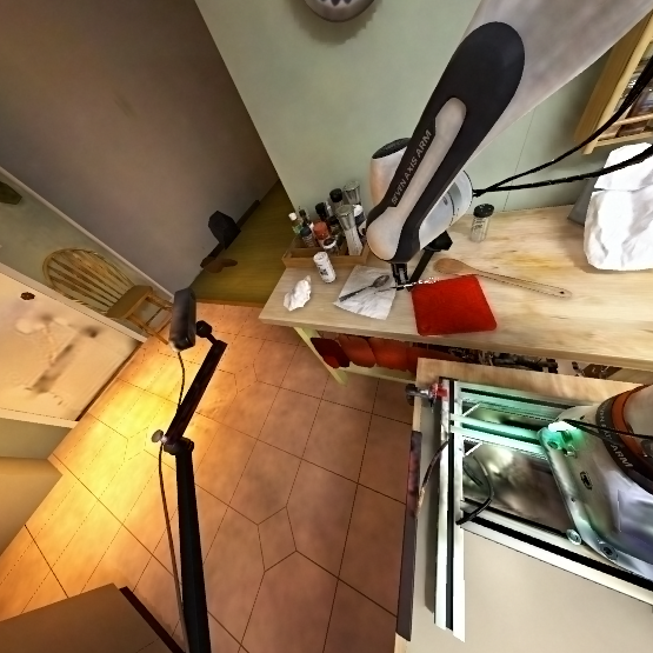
What's the z-distance of the crumpled tissue @ (291, 300) from the camera?
79.8 cm

Is the red trivet mat @ (471, 314) in front of the hanging red oven mitt @ (324, 348), as seen from the camera?
yes

If you measured straight from the spot at pixel (406, 462) to the white napkin @ (378, 305) with a ruler, what would you get?
98.9 cm

Distance from camera: which is greater, the spot at pixel (213, 522) or the white napkin @ (378, 305)?
the spot at pixel (213, 522)

Is the spot at pixel (493, 639) nearer the camera than the spot at pixel (508, 133), or is it the reverse?
the spot at pixel (493, 639)

Between the spot at pixel (420, 426) and the spot at pixel (406, 462), which is nearer the lens?
the spot at pixel (420, 426)

closest to cam between the spot at pixel (295, 172) and the spot at pixel (208, 605)?
the spot at pixel (295, 172)

what is distance between the red trivet mat @ (471, 314) and the crumpled tissue @ (291, 300)
56.8 cm

